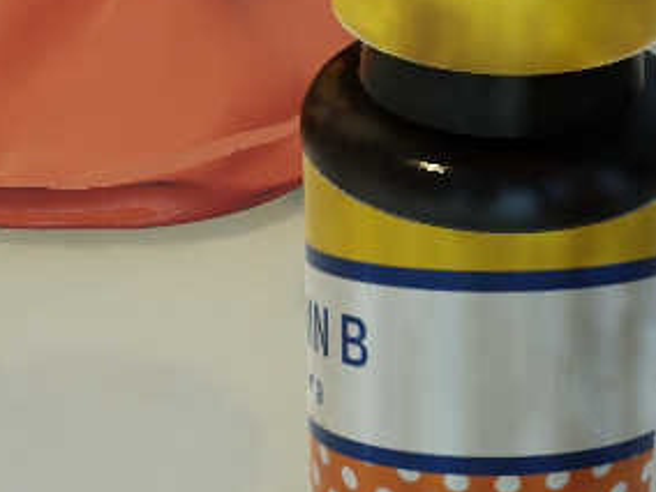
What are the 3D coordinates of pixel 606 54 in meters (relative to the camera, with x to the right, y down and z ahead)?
(0.030, -0.021, 0.217)

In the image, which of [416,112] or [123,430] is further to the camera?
[123,430]

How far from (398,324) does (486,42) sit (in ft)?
0.120

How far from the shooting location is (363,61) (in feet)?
0.767

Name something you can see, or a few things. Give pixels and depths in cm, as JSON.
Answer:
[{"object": "brown bottle", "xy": [543, 451], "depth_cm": 23.7}]

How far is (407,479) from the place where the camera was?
24.2 cm

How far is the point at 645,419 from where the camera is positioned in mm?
244

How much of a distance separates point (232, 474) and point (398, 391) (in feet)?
0.255

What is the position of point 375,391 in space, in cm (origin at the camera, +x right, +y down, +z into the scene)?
(0.6, 1.7, 23.9)

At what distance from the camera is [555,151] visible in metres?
0.222

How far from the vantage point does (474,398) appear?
23.3 cm

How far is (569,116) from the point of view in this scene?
0.223 metres

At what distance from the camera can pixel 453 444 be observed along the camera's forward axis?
0.777ft

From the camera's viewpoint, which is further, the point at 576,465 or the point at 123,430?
the point at 123,430

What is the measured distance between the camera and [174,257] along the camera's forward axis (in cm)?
36.3
